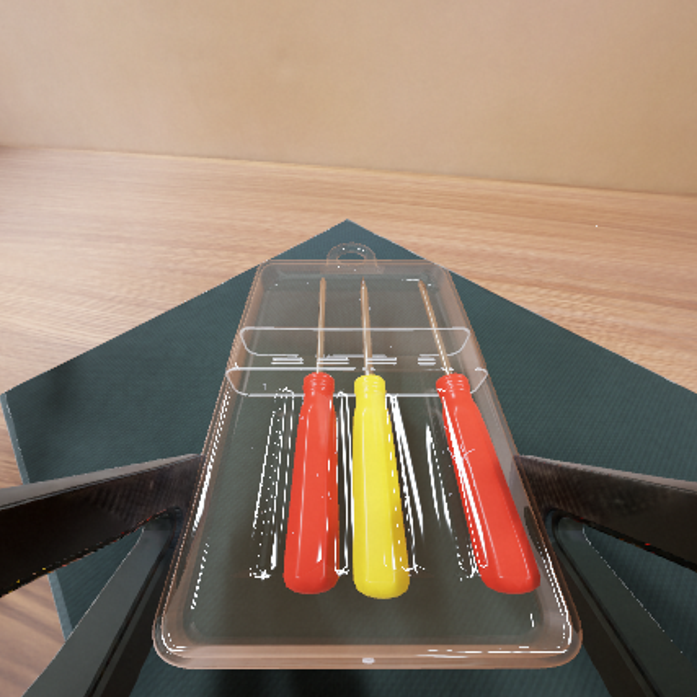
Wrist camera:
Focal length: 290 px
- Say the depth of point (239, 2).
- 33.6 centimeters
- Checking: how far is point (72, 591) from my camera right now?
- 6.7 centimeters
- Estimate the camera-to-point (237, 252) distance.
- 30.5 centimeters
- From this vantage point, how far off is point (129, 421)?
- 9.6 centimeters
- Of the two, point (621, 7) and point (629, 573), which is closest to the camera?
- point (629, 573)
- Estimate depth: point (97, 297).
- 25.8 centimeters
